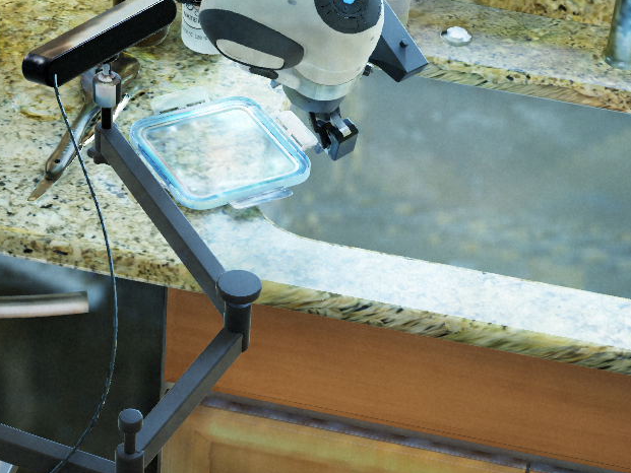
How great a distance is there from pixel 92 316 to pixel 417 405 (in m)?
0.379

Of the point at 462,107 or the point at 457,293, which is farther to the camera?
the point at 462,107

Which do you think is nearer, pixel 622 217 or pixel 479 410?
pixel 479 410

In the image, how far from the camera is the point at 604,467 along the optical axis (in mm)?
2233

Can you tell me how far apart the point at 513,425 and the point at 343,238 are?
48.0cm

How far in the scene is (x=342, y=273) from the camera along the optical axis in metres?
2.163

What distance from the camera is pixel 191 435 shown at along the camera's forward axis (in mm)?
2333

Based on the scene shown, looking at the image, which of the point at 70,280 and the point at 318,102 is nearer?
the point at 318,102

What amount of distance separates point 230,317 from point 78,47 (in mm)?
301

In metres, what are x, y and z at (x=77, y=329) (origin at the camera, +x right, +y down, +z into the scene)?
(-0.271, 0.106, 2.303)

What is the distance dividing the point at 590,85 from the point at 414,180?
0.908 feet

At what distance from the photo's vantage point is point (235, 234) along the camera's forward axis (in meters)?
2.201

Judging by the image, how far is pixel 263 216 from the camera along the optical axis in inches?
87.85

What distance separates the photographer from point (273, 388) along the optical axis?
226.2 cm

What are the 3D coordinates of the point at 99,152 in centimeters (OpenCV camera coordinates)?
(-21.0, -8.2, 196.6)

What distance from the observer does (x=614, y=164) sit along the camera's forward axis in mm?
2562

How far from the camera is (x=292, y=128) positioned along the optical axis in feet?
7.722
